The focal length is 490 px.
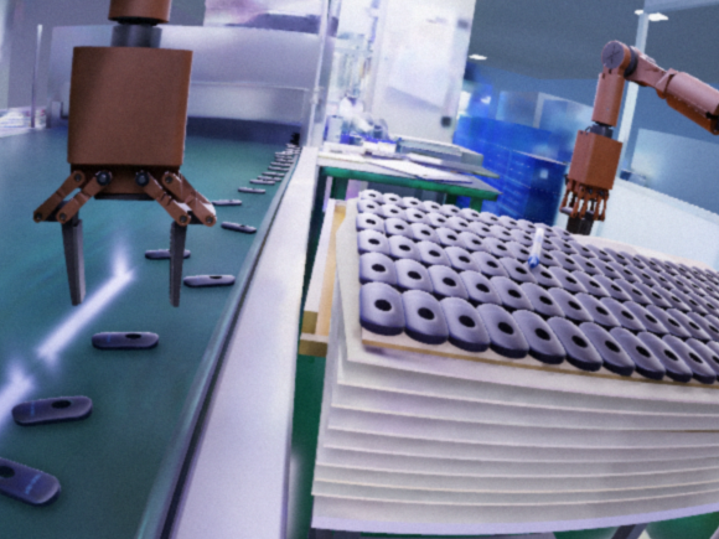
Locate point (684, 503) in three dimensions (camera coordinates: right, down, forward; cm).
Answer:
(22.7, 16.0, 26.3)

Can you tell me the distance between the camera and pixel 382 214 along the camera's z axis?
0.45 meters

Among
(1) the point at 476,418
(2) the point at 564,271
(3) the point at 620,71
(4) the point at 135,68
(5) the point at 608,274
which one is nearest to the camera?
(1) the point at 476,418

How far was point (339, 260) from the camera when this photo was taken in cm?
33.4

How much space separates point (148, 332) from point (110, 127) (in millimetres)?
174

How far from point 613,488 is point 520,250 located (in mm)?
228

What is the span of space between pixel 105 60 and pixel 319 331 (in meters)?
0.30

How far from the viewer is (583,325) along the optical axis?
0.927 ft

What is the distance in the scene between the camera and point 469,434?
0.760ft

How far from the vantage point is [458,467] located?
0.24 m

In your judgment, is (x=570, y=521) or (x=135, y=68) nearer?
(x=570, y=521)

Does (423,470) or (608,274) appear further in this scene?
(608,274)

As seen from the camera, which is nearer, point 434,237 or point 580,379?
point 580,379

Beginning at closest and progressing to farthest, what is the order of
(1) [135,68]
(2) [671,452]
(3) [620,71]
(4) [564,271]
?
(2) [671,452] < (1) [135,68] < (4) [564,271] < (3) [620,71]

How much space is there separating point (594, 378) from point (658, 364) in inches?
1.88

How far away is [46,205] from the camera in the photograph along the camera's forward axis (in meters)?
0.30

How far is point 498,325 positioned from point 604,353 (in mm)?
63

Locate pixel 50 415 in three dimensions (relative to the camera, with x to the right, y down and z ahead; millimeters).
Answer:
(-196, 92, 259)

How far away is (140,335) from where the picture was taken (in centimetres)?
37.3

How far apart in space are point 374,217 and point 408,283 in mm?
148

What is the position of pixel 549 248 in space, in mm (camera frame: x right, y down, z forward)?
(184, -21, 453)

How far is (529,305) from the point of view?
0.975ft

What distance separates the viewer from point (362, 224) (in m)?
0.40
